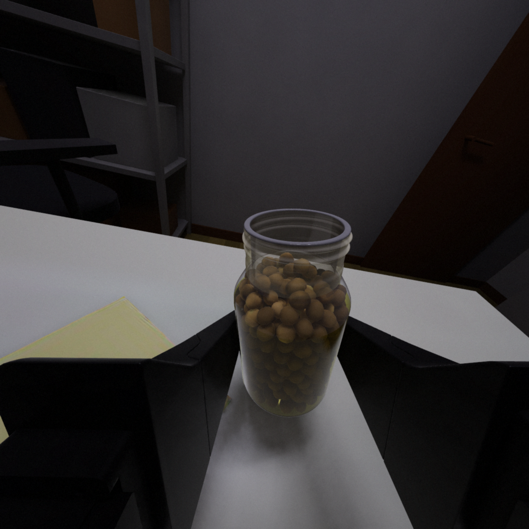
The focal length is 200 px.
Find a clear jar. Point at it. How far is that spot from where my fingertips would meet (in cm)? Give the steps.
Where the fingertips would meet: at (282, 320), depth ≈ 10.8 cm
Clear jar: at (306, 286), depth ≈ 5.9 cm
Ahead = object depth - fingertip depth = 5.9 - 10.8 = -4.9 cm
Right of the fingertips ≈ 0.3 cm
Down from the fingertips ≈ -2.4 cm
Distance = √(ahead² + right² + down²) = √((-4.9)² + 0.3² + (-2.4)²) = 5.5 cm
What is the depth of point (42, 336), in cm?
12.9
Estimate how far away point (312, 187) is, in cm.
132.4
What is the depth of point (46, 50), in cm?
94.0
